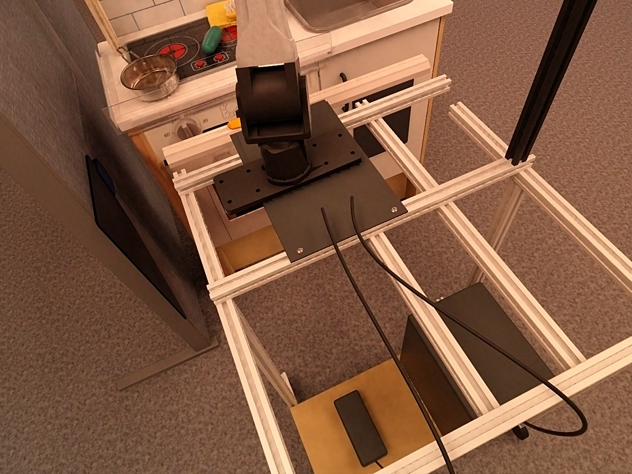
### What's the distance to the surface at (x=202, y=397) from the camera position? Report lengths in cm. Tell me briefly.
The surface at (x=202, y=397) sits about 105.9 centimeters away.

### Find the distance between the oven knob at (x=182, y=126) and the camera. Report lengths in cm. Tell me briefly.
That's 73.5 centimeters.

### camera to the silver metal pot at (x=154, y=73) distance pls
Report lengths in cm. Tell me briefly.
I'd say 75.4 centimeters.

